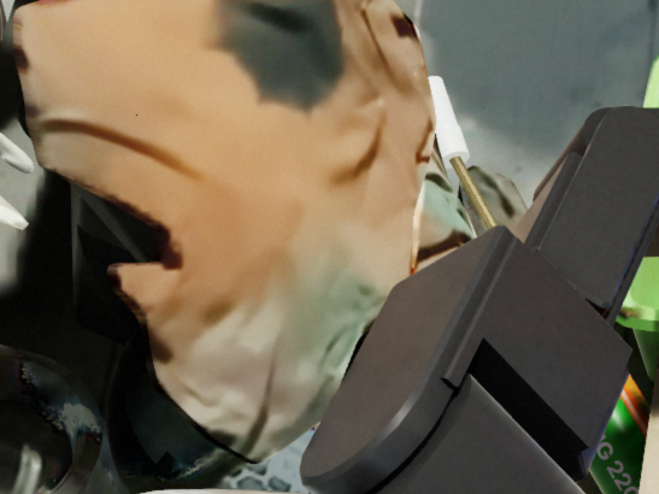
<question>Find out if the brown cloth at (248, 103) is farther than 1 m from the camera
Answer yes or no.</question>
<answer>Yes.</answer>
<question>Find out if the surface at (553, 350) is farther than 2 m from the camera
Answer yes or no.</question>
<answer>No.</answer>
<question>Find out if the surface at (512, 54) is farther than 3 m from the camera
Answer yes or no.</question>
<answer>No.</answer>
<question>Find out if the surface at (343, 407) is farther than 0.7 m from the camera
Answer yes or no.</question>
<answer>Yes.</answer>
